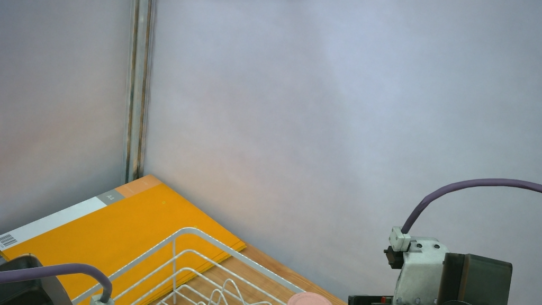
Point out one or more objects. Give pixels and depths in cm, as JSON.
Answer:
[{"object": "white dish rack", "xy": [259, 268], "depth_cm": 89.8}]

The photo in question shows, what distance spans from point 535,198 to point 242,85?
1.519 feet

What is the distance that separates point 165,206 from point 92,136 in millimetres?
176

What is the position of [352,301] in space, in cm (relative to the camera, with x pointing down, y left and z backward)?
(14.9, -8.2, -65.5)

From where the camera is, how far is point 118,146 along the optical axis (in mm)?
1202

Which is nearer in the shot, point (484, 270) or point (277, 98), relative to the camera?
point (484, 270)

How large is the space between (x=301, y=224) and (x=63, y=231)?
384 mm

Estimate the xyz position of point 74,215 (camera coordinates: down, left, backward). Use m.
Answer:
(0.105, 0.329, -1.093)

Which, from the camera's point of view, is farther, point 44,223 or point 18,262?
point 44,223

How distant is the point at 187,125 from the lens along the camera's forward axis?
113.6 cm

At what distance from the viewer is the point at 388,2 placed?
0.849 m

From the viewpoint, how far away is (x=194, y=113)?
43.91 inches

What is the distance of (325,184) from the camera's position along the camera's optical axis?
100.7 cm

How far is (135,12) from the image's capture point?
1.070 meters

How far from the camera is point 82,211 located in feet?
3.629

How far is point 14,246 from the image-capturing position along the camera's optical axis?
3.303ft

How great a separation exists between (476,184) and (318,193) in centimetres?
44.0

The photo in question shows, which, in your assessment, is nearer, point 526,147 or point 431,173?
point 526,147
